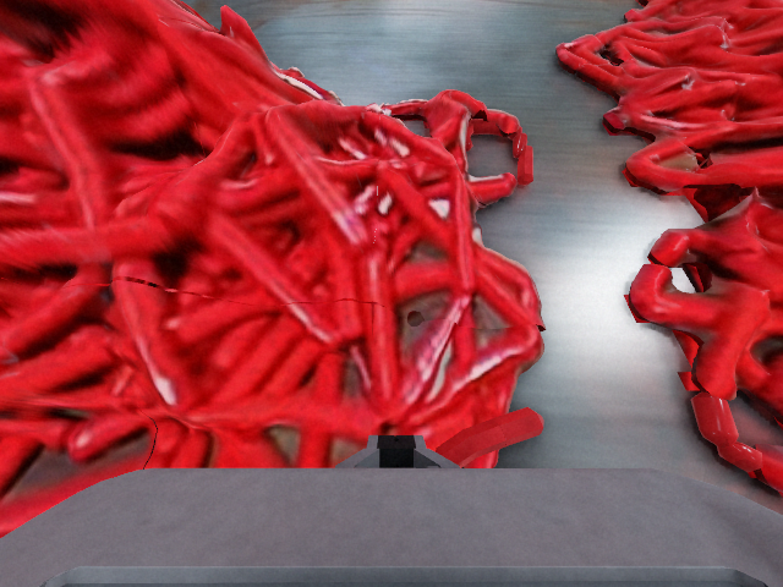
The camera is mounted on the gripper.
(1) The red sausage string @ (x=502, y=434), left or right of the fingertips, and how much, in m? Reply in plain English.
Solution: The lateral offset of the red sausage string @ (x=502, y=434) from the gripper fingertips is 0.061 meters right.
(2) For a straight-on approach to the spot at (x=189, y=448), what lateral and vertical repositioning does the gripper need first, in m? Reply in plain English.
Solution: To center the spot at (x=189, y=448) on the tool axis, the gripper moves 0.117 meters left and 0.003 meters down.
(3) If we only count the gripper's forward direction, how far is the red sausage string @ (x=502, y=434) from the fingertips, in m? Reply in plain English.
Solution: The fingertips would draw level with the red sausage string @ (x=502, y=434) after a forward move of 0.006 meters.
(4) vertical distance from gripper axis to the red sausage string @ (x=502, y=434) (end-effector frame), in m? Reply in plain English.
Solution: The gripper-frame vertical offset from the gripper line to the red sausage string @ (x=502, y=434) comes out to 0.004 meters up.
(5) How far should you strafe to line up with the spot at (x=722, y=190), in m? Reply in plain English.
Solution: The left-right offset of the spot at (x=722, y=190) with respect to the end effector is 0.297 meters right.
